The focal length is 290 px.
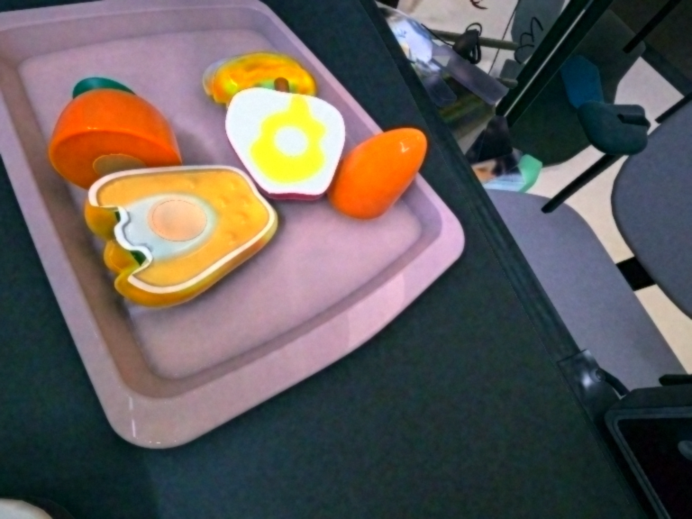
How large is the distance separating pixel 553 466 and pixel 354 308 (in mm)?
98

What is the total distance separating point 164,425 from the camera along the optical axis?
0.08 meters

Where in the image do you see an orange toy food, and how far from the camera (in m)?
(180, 228), 0.100 m

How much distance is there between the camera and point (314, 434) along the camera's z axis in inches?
3.96

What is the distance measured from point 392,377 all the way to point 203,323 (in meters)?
0.07

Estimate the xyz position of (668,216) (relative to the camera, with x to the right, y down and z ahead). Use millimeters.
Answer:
(588, -78, 534)

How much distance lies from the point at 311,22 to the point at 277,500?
27.7 centimetres

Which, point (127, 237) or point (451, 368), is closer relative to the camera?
point (127, 237)

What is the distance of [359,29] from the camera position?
22.4 centimetres

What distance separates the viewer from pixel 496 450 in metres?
0.11

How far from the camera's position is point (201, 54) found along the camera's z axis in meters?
0.17

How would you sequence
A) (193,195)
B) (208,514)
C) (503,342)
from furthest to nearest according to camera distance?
(503,342)
(193,195)
(208,514)

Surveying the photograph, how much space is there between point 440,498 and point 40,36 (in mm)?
266

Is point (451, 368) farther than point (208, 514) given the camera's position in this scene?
Yes

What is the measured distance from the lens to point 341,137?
133mm

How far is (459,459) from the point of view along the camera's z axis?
10.6 centimetres

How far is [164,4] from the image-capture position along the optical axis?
167 mm

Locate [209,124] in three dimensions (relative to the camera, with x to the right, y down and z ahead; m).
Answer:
(-0.069, -0.068, 0.148)
